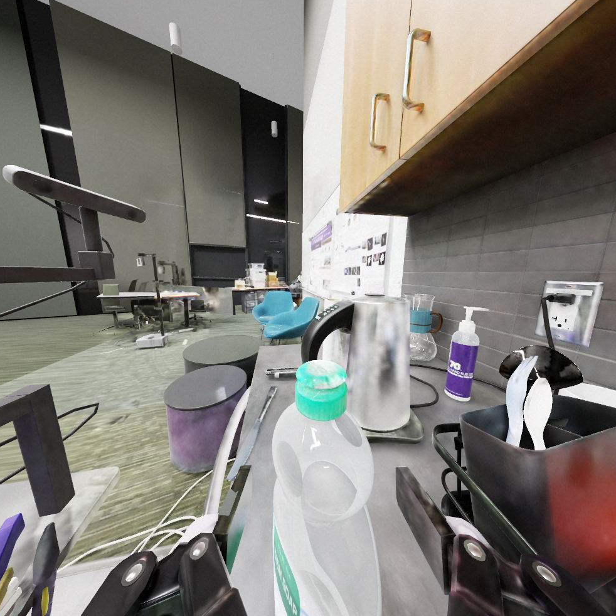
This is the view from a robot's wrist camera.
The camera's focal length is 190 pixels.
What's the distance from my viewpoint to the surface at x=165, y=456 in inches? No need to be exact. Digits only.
47

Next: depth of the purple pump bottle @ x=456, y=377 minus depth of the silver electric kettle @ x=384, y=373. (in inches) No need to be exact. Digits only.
5

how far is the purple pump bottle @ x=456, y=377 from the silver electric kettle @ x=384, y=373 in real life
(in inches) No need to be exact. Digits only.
10

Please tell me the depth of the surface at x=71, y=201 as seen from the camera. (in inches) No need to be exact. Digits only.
13

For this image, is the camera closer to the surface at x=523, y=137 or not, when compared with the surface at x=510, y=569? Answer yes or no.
no

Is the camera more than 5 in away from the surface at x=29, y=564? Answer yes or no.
yes

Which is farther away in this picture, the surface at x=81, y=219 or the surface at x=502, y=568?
surface at x=81, y=219

